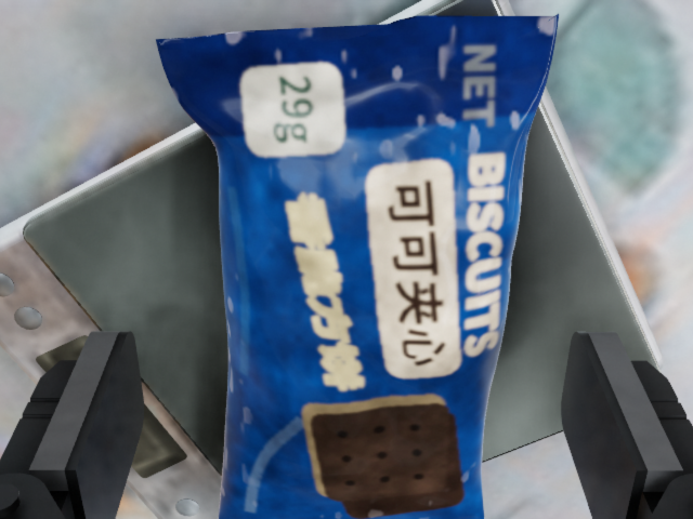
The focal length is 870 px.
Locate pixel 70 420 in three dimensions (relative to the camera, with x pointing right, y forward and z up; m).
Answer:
(-0.042, 0.131, -0.024)

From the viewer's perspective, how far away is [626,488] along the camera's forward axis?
12.6 cm

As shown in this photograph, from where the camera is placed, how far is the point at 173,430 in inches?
7.82

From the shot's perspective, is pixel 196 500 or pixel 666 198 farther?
pixel 196 500

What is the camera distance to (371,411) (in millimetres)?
157

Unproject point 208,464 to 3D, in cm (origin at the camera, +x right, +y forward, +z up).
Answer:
(-3.2, 20.4, -4.8)

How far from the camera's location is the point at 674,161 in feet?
0.578

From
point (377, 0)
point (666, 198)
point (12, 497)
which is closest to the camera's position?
point (12, 497)

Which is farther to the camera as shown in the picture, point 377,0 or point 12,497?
point 377,0

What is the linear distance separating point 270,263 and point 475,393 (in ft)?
0.153

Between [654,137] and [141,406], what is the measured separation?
0.370 ft

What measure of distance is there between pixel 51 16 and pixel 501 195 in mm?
89

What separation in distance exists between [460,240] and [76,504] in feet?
0.234

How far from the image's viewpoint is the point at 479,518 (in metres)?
0.183

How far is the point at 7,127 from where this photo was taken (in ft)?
0.565

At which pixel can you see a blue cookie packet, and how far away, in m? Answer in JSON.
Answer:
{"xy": [393, 147], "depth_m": 0.137}

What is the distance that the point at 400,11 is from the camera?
6.33 inches

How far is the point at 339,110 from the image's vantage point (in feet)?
0.453
